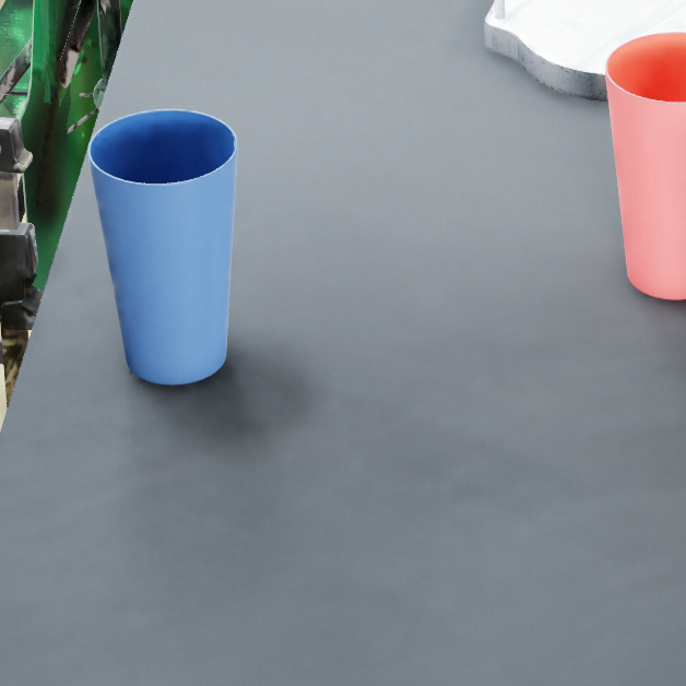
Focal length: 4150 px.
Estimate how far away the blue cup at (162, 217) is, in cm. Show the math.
True size ≈ 16.4 cm
Endpoints: (162, 109), (162, 384)
Apparent size = 384 − 109 = 275 px
Distance from the camera = focal length × true size / apparent size = 4150 × 16.4 / 275 = 247.5 cm
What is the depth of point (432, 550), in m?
2.329
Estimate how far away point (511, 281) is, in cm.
257.1
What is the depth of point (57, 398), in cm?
246.5
